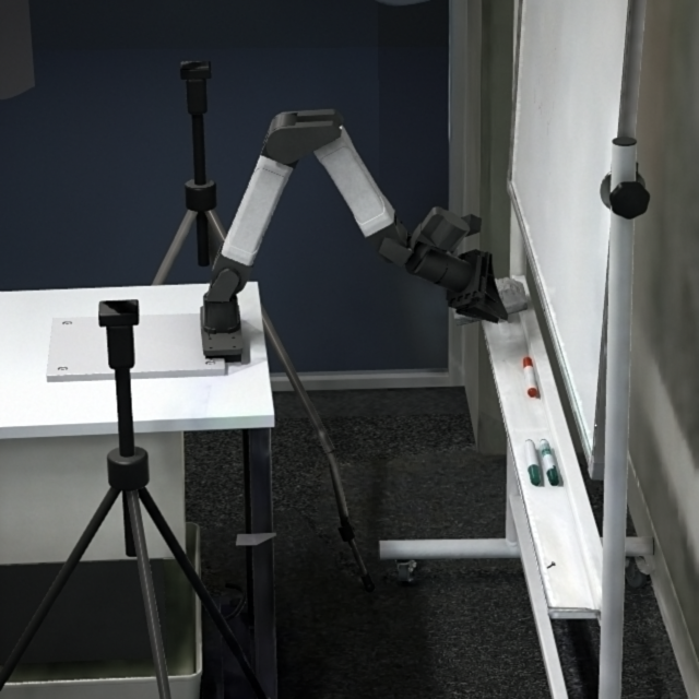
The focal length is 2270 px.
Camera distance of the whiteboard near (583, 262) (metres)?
3.27 meters
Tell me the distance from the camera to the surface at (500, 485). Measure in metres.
5.02 meters
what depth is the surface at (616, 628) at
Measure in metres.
3.18 meters
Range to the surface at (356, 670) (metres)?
4.34 meters
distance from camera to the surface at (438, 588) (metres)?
4.62 meters
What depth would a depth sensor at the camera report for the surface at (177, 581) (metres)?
4.27 meters
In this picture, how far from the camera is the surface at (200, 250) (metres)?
4.58 meters
